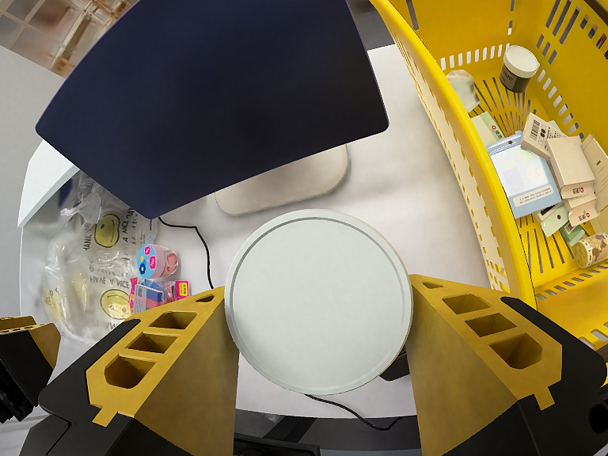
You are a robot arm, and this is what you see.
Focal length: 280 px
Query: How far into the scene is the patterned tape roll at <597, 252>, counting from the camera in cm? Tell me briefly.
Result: The camera is 21.0 centimeters from the patterned tape roll at <597, 252>.
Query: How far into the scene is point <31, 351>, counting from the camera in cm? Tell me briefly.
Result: The camera is 11.5 centimeters from point <31, 351>.
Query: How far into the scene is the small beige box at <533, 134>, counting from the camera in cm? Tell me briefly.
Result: The camera is 26.0 centimeters from the small beige box at <533, 134>.
